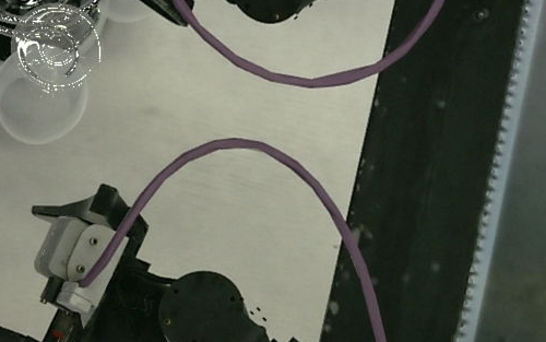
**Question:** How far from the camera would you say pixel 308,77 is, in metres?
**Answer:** Looks like 2.06 metres.

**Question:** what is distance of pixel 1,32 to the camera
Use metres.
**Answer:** The camera is 1.81 metres from pixel 1,32.

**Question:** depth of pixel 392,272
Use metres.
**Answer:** It's 2.04 metres away.

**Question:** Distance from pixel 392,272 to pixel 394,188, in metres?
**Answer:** Close to 0.07 metres.

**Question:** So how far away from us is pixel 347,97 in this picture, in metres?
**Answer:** The camera is 2.06 metres from pixel 347,97.

